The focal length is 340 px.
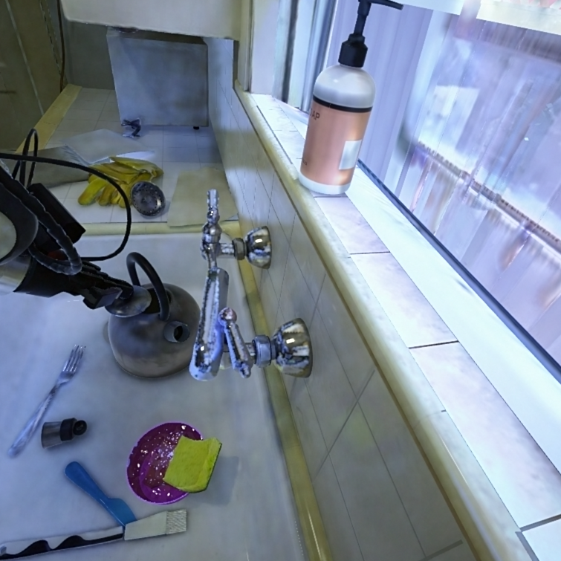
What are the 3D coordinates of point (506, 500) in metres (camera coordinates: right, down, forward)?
(0.117, 0.114, 0.174)

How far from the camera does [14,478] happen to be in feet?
1.754

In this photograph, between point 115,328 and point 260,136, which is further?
point 115,328

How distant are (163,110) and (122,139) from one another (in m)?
0.176

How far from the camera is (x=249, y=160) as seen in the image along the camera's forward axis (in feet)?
2.153

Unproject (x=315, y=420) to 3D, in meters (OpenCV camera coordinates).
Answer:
(0.040, 0.161, 0.390)

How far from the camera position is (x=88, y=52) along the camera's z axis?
1365 millimetres

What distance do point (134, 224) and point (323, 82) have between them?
0.581 m

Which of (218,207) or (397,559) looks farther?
(218,207)

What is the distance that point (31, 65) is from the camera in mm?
1347

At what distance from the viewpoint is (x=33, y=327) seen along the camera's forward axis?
0.733m

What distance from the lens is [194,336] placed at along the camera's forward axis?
2.263 feet

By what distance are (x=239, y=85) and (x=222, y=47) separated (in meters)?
0.242

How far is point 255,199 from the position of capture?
24.57 inches

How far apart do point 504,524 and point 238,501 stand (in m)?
0.481

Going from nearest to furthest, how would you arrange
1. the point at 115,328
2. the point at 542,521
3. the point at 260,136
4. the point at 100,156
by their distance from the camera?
1. the point at 542,521
2. the point at 260,136
3. the point at 115,328
4. the point at 100,156

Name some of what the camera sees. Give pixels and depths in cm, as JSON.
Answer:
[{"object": "purple bowl", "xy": [143, 466], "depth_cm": 52.7}, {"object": "steel fork", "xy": [22, 435], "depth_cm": 57.9}, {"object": "soap bottle", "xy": [344, 121], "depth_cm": 34.6}]

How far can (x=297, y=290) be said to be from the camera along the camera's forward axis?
420 millimetres
